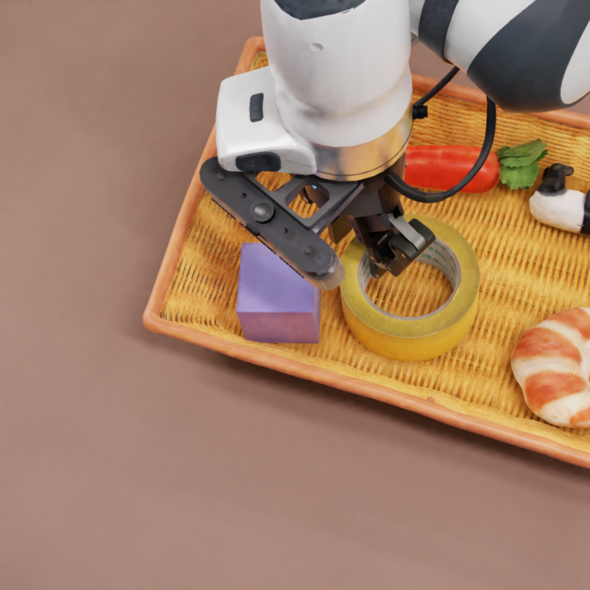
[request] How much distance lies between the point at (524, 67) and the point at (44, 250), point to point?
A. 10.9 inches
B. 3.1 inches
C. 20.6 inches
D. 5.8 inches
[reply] C
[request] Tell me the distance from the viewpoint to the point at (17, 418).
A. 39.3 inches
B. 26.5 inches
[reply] A
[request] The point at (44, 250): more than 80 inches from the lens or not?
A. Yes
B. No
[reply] B
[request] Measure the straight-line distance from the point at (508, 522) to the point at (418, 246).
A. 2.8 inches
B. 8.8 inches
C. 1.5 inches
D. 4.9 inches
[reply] B
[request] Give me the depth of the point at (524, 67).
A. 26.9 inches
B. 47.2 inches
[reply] A
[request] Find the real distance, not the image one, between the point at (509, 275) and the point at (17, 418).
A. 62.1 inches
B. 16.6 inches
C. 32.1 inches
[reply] B
